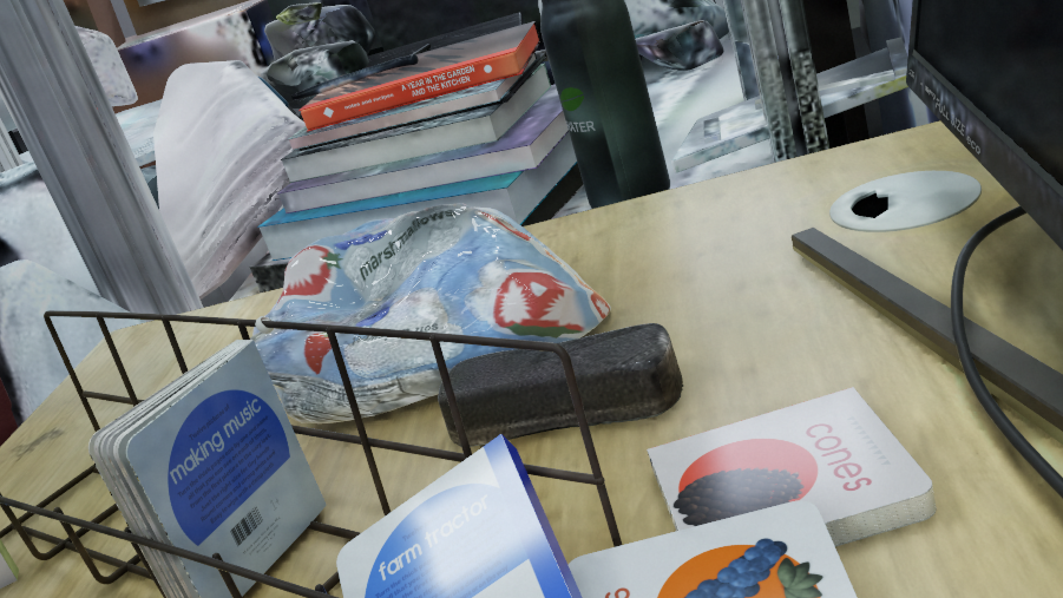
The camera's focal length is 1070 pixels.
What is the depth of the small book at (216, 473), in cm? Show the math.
Physical size ≈ 9.2 cm
Opposite edges: (126, 523), (294, 432)
Apparent size = √((294 - 126)² + (523 - 432)²) = 191 px
Depth = focal length × physical size / apparent size = 1070 × 9.2 / 191 = 51.5 cm
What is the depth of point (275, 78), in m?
1.447
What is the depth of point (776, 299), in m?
0.628
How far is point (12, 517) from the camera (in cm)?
58.4
